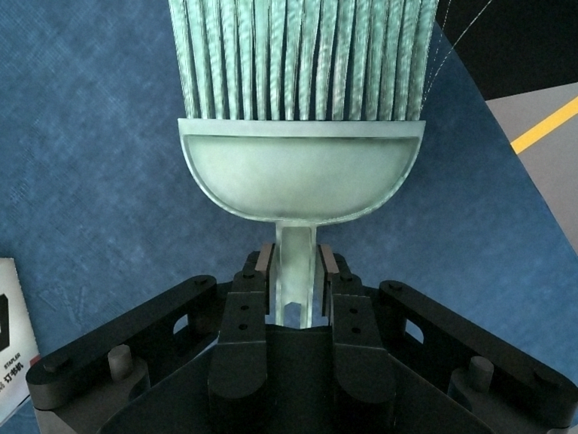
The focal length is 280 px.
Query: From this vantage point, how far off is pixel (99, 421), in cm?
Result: Looks like 6.3 cm.
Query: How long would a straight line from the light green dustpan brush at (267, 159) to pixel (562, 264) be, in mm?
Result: Straight line: 277 mm.
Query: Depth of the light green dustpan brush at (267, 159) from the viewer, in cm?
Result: Around 14.5 cm.
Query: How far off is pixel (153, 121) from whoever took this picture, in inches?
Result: Its depth is about 8.5 in.
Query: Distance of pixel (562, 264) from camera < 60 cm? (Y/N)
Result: Y
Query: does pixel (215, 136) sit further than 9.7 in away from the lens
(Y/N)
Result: N
